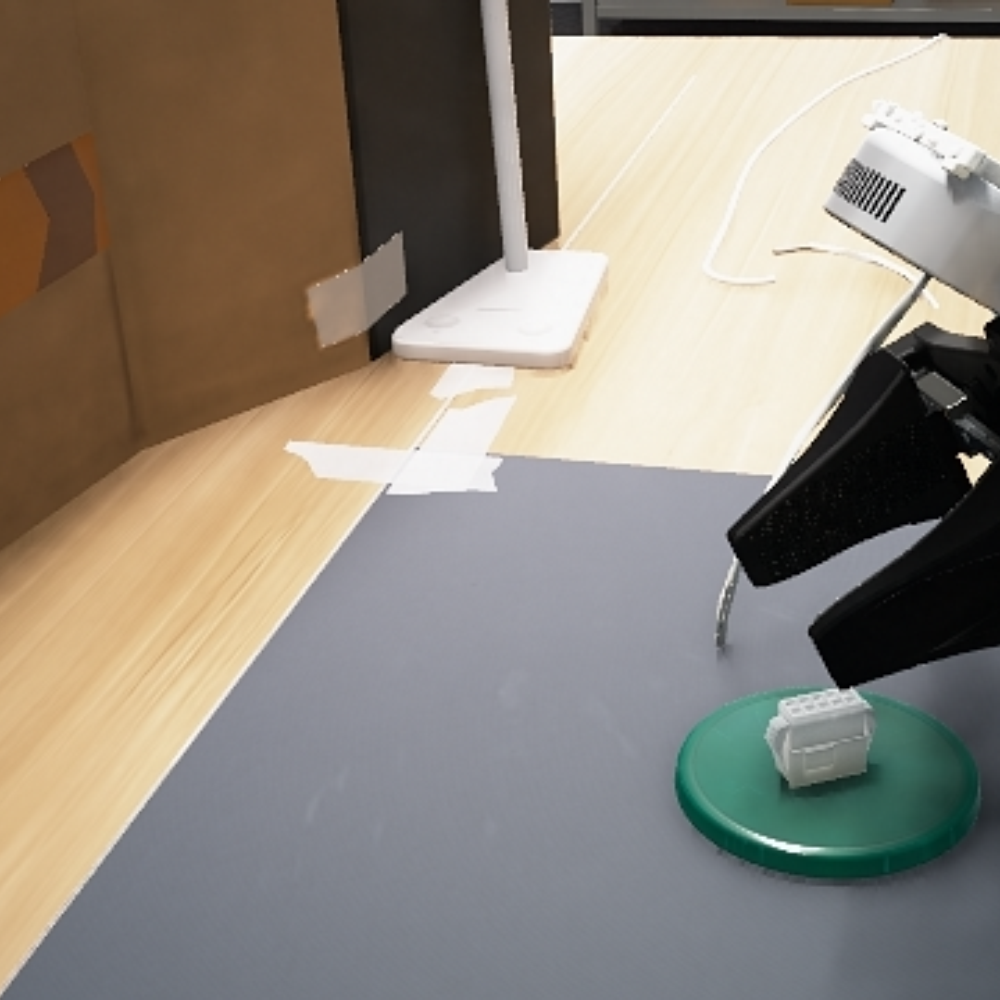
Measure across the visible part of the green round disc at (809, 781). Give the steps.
Actual size ≈ 8.7 cm
Edges: (675, 781), (979, 781)
Size in the image = 979 − 675 = 304 px
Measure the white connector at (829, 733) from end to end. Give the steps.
Actual size ≈ 3.3 cm
Edges: (772, 747), (877, 723)
Size in the image = √((877 − 772)² + (747 − 723)²) = 108 px
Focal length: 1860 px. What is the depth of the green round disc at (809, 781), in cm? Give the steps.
Distance from the camera = focal length × actual size / size in the image = 1860 × 8.7 / 304 = 53.2 cm
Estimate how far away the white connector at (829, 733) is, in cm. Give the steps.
Distance from the camera = focal length × actual size / size in the image = 1860 × 3.3 / 108 = 56.8 cm
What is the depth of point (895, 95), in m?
1.198
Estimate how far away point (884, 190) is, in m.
0.465
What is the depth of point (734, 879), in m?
0.516
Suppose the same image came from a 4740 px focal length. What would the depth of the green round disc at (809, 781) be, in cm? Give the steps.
Distance from the camera = focal length × actual size / size in the image = 4740 × 8.7 / 304 = 135.7 cm
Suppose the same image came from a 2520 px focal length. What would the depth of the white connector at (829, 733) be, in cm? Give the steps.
Distance from the camera = focal length × actual size / size in the image = 2520 × 3.3 / 108 = 77.0 cm
